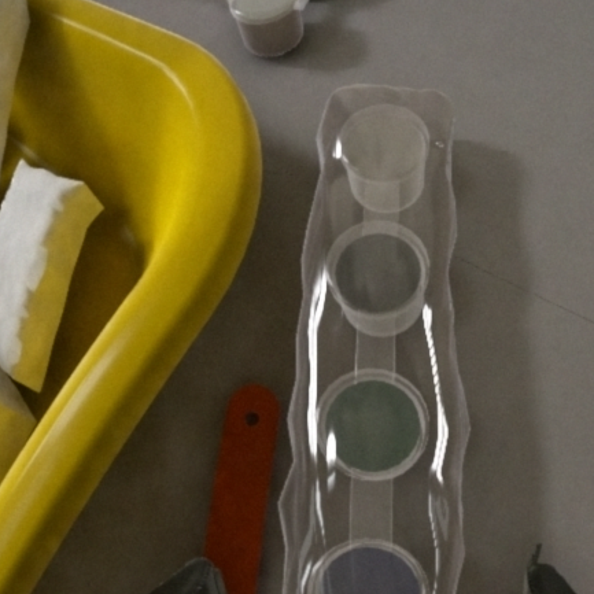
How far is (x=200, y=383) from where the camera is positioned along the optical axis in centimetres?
14.3

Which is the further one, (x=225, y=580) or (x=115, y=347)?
(x=225, y=580)

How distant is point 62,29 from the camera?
13.7cm

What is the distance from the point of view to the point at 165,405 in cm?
14.3

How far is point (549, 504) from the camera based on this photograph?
116 mm

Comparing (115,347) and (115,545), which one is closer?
(115,347)

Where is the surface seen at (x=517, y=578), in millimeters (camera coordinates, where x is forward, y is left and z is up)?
(112, -43, -63)

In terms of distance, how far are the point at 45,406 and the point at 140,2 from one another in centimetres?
15.5

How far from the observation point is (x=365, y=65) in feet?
0.566

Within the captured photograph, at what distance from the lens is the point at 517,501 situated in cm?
11.8

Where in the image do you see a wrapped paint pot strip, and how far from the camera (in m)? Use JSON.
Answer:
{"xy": [357, 417], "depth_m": 0.109}

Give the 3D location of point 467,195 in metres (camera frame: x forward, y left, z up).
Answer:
(0.149, -0.045, 0.027)

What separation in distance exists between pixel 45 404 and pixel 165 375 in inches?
2.59

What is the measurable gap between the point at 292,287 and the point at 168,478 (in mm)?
57

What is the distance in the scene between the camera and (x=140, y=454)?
0.139 m

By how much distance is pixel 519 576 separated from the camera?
0.112 m

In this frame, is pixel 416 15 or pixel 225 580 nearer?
pixel 225 580

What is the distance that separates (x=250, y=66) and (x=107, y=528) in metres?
0.142
